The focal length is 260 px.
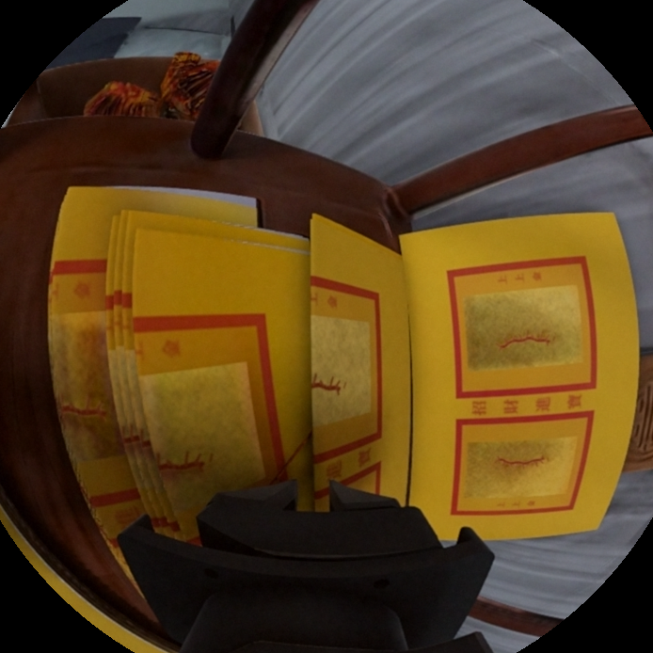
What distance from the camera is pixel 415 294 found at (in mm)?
246

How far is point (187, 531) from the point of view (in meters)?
0.088

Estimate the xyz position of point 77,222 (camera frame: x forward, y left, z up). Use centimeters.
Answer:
(7.8, 11.9, 5.0)

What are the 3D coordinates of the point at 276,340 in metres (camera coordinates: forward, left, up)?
(0.147, 0.029, -0.008)

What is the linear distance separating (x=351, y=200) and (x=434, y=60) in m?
0.289

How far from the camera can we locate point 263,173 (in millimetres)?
167

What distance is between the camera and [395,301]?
0.739 feet

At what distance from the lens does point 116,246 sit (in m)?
0.092

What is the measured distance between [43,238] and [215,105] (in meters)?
0.122

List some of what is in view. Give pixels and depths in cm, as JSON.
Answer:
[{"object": "yellow sheet", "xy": [374, 453], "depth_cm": 18.7}]

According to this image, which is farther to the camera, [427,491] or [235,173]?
[427,491]

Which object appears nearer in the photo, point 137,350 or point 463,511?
point 137,350

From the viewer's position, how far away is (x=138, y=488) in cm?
8.5

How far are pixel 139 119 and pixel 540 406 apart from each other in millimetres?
398

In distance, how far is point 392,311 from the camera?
220 mm

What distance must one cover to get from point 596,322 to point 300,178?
0.288 m

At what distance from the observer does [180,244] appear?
10.7 centimetres

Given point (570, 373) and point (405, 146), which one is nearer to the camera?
point (570, 373)
